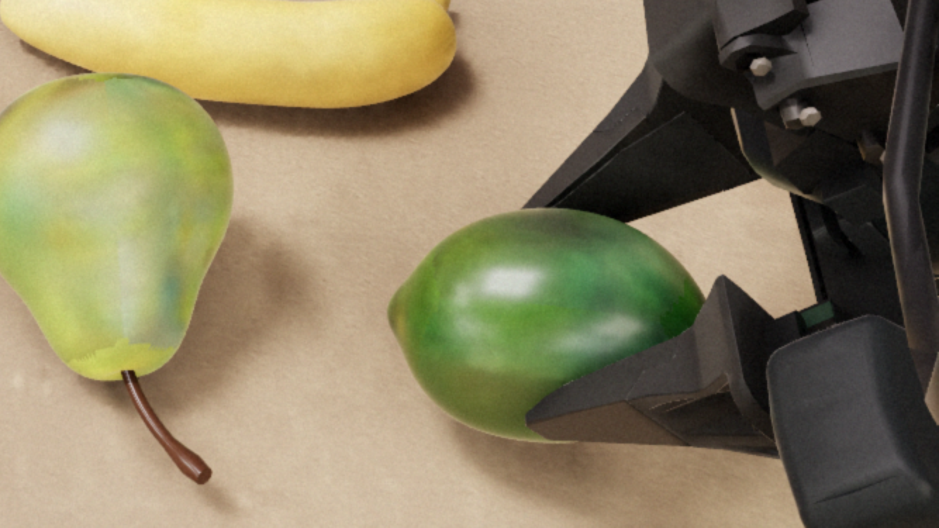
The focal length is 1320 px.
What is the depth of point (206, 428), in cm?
34.7
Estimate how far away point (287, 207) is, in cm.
41.3
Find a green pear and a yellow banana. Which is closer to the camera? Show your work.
Green pear: pixel (116, 164), depth ~ 32.6 cm
Yellow banana: pixel (401, 52), depth ~ 43.5 cm
Comparison: 32.6 < 43.5
Answer: green pear
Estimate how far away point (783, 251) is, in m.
0.44
